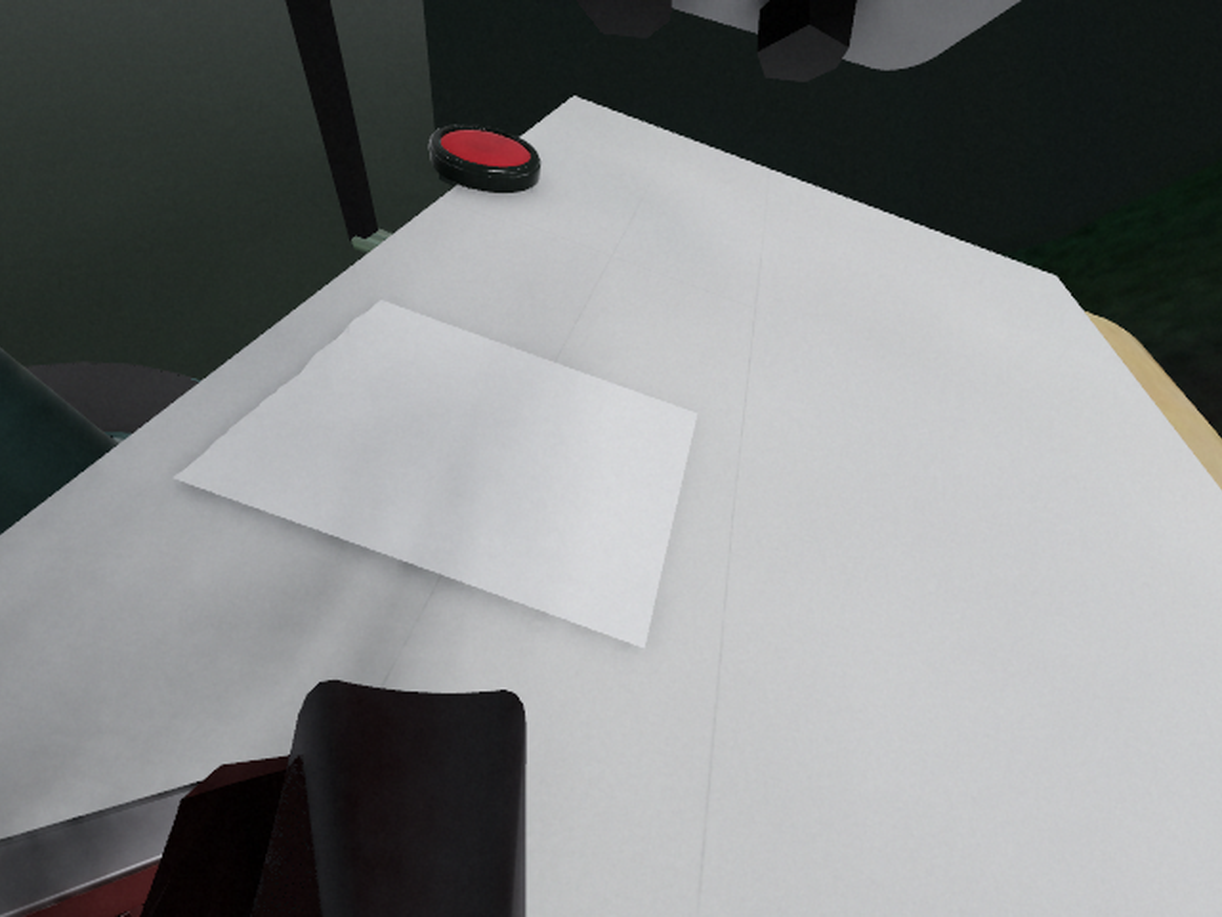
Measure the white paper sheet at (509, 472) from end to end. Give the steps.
Actual span ≈ 14.7 cm
Edges: (279, 389), (669, 530)
Span in the image = √((669 - 279)² + (530 - 389)²) = 415 px
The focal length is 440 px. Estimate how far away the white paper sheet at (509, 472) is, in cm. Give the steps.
Distance = focal length × actual span / span in the image = 440 × 14.7 / 415 = 15.6 cm
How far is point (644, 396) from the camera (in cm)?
19.5
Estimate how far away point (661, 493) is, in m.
0.17
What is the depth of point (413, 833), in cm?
1.6
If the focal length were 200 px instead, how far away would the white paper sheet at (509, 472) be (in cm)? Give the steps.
Distance = focal length × actual span / span in the image = 200 × 14.7 / 415 = 7.1 cm
